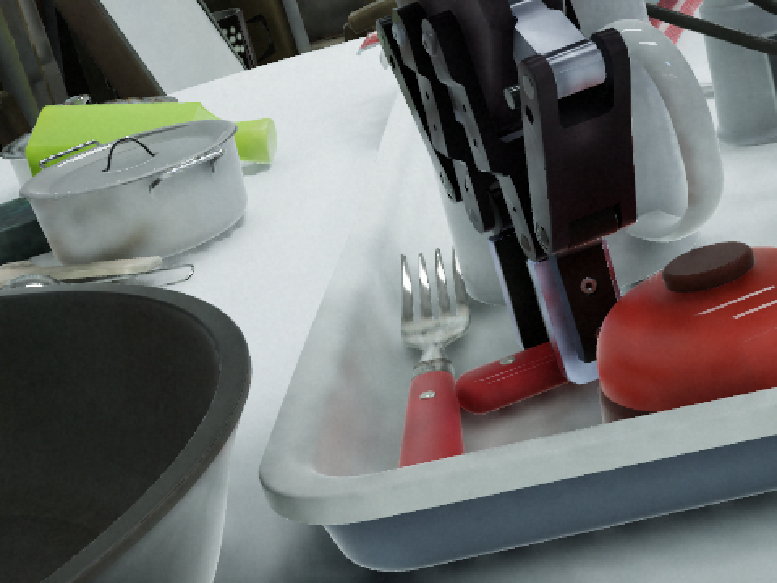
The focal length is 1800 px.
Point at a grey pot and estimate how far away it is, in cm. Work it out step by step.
Location: (195, 217)
Edges: (47, 241), (242, 177)
Span in the image = sqrt((242 - 47)^2 + (241 - 177)^2) = 205 px
Actual span ≈ 8.8 cm
Distance = focal length * actual span / span in the image = 1800 * 8.8 / 205 = 77.3 cm
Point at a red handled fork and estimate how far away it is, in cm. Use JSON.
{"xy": [423, 428], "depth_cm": 47.5}
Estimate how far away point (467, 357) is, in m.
0.55
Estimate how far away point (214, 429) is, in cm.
38.8
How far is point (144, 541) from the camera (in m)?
0.35
